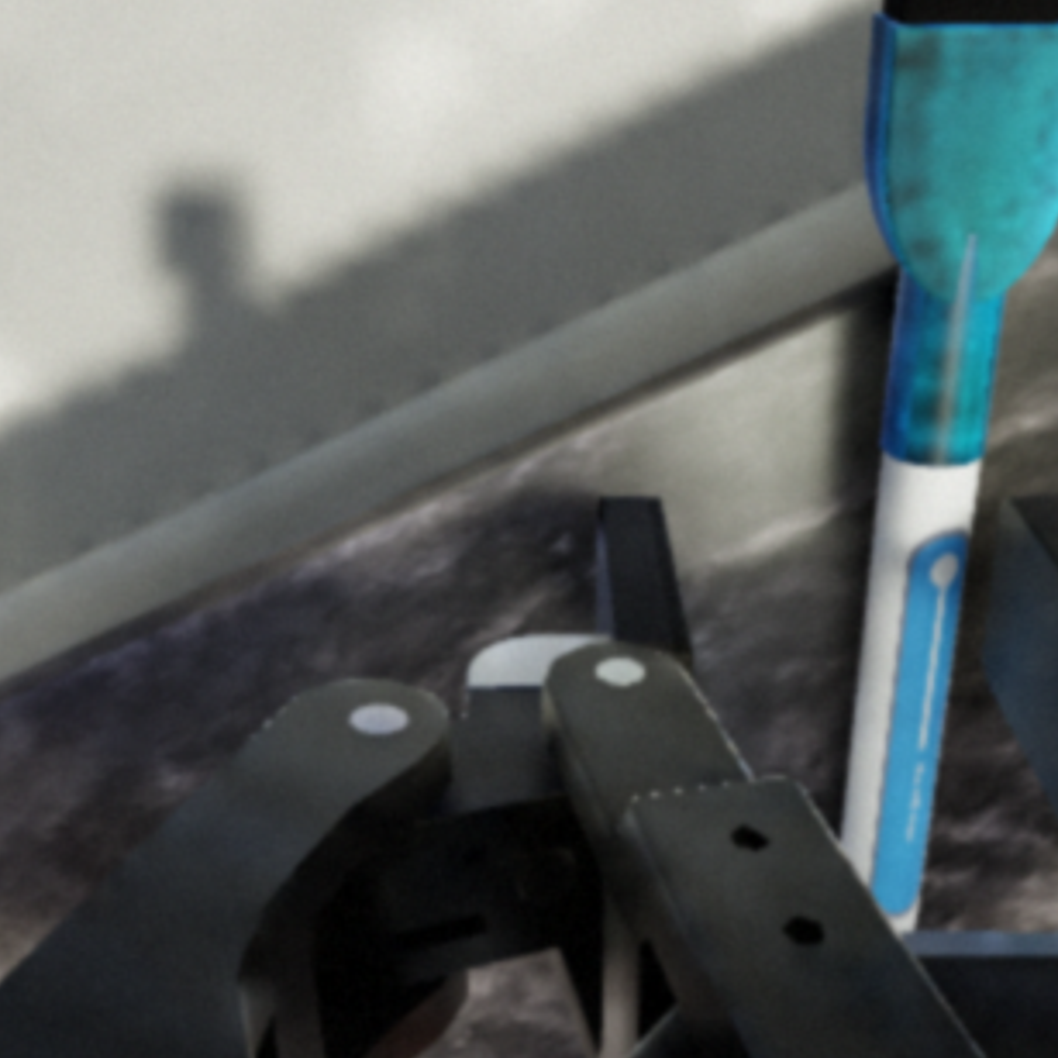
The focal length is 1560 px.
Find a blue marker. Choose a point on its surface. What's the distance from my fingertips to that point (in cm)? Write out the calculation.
Where the fingertips would meet: pixel (821, 573), depth ≈ 16.8 cm
Blue marker: pixel (959, 336), depth ≈ 15.2 cm
Ahead = object depth - fingertip depth = 15.2 - 16.8 = -1.6 cm
Right of the fingertips ≈ 1.0 cm
Down from the fingertips ≈ -2.2 cm
Total distance = sqrt(ahead^2 + right^2 + down^2) = sqrt((-1.6)^2 + 1.0^2 + (-2.2)^2) = 2.9 cm
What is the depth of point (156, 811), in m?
0.192
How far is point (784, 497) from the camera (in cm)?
17.3
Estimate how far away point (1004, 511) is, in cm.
16.1
